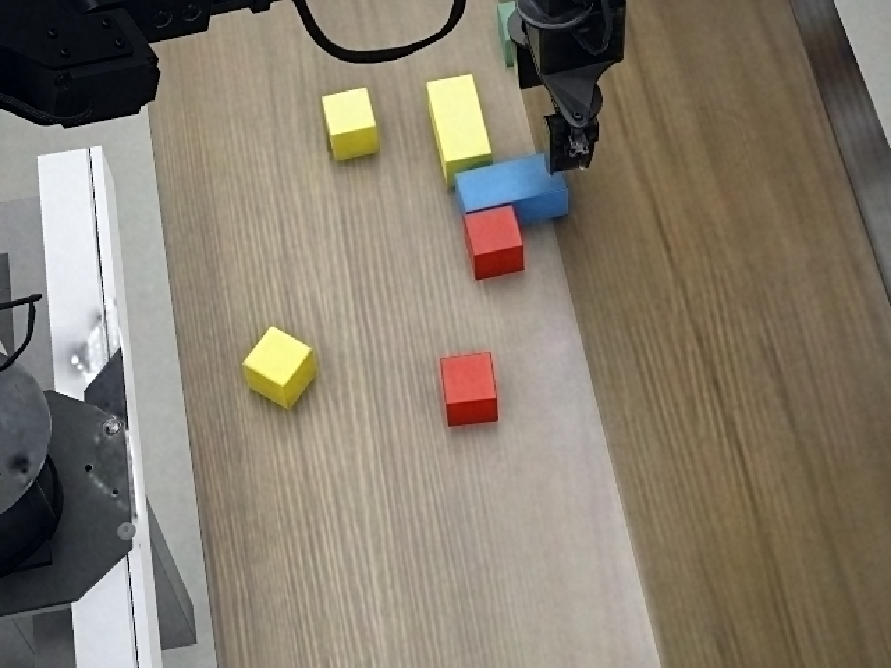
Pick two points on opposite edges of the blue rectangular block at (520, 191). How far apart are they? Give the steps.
Physical size ~ 6.4 cm
Edges: (458, 206), (564, 181)
Size in pixels = sqrt((564 - 458)**2 + (206 - 181)**2) = 109 px
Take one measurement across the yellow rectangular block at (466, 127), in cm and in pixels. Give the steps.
Physical size ~ 2.9 cm
Edges: (435, 135), (484, 124)
Size in pixels = sqrt((484 - 435)**2 + (135 - 124)**2) = 50 px
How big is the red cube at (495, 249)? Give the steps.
Physical size ~ 3.9 cm
Edges: (487, 210), (501, 275)
Size in pixels = sqrt((501 - 487)**2 + (275 - 210)**2) = 66 px
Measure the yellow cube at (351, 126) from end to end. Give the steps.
Physical size ~ 3.9 cm
Edges: (343, 92), (358, 155)
Size in pixels = sqrt((358 - 343)**2 + (155 - 92)**2) = 65 px
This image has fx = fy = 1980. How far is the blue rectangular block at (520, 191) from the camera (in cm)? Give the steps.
Distance = focal length * physical size / size in pixels = 1980 * 6.4 / 109 = 116.3 cm
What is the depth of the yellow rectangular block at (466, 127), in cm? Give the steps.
Distance = focal length * physical size / size in pixels = 1980 * 2.9 / 50 = 114.8 cm
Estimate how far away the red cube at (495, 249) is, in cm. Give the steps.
Distance = focal length * physical size / size in pixels = 1980 * 3.9 / 66 = 117.0 cm
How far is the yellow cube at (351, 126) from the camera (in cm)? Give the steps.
Distance = focal length * physical size / size in pixels = 1980 * 3.9 / 65 = 118.8 cm
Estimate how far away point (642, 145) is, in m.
1.19
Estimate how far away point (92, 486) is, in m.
1.10
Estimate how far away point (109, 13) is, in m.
0.82
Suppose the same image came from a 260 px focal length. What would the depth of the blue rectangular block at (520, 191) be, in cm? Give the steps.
Distance = focal length * physical size / size in pixels = 260 * 6.4 / 109 = 15.3 cm
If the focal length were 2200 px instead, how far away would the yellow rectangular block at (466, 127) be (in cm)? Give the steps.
Distance = focal length * physical size / size in pixels = 2200 * 2.9 / 50 = 127.6 cm
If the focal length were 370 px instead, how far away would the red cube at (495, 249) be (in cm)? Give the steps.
Distance = focal length * physical size / size in pixels = 370 * 3.9 / 66 = 21.9 cm
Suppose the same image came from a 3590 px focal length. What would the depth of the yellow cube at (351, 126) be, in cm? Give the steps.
Distance = focal length * physical size / size in pixels = 3590 * 3.9 / 65 = 215.4 cm
